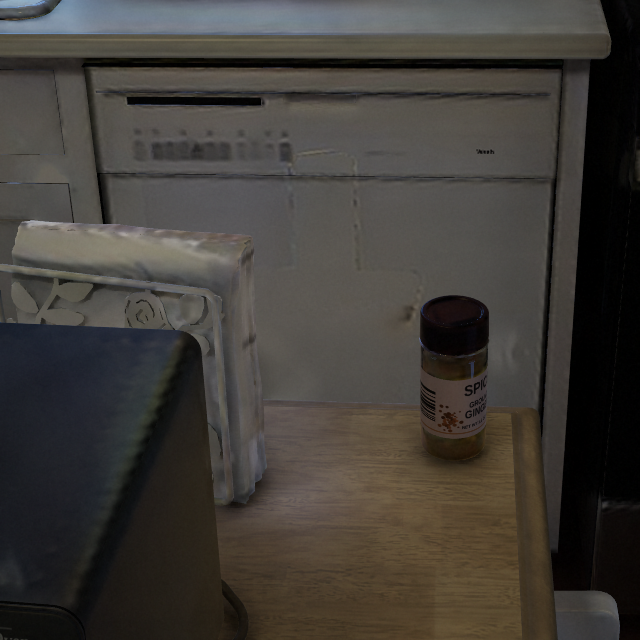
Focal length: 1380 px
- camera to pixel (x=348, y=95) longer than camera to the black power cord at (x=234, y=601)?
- Yes
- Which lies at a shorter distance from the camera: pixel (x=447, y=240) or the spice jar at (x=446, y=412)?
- The spice jar at (x=446, y=412)
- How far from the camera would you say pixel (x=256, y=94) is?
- Approximately 1.78 m
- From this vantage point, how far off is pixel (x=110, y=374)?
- Approximately 0.63 m
